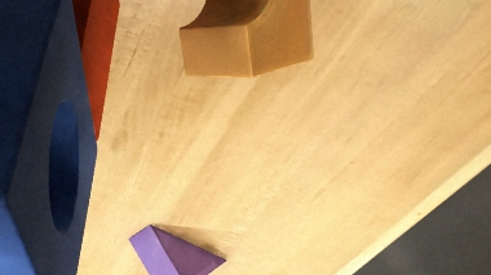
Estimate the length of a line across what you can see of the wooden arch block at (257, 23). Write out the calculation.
Real span ≈ 4.8 cm
Edge pixels: (188, 23), (311, 23)
Apparent span = 311 - 188 = 123 px
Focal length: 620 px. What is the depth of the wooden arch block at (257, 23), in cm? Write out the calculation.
Distance = focal length * real span / apparent span = 620 * 4.8 / 123 = 24.2 cm
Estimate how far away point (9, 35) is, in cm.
15.1
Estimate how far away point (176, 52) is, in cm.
43.6
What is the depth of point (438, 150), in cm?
52.4
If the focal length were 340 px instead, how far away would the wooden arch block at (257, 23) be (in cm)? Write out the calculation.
Distance = focal length * real span / apparent span = 340 * 4.8 / 123 = 13.3 cm
